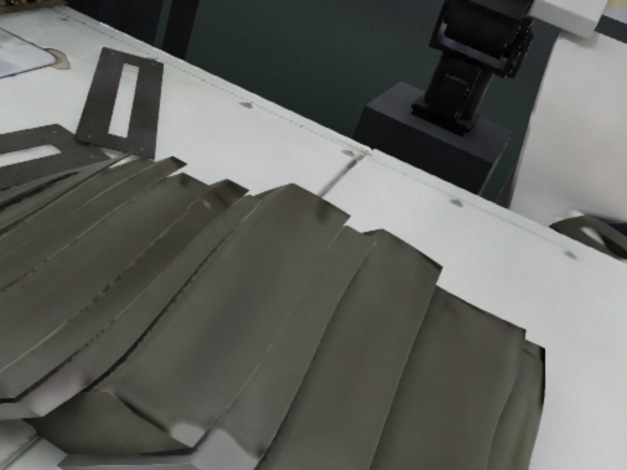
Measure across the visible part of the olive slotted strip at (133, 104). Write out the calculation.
Real span: about 5.5 cm
Opposite edges: (88, 93), (159, 111)
Span in the image = sqrt((159 - 88)^2 + (111 - 93)^2) = 73 px
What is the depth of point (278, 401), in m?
0.310
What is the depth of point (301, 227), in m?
0.423
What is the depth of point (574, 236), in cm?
75.7
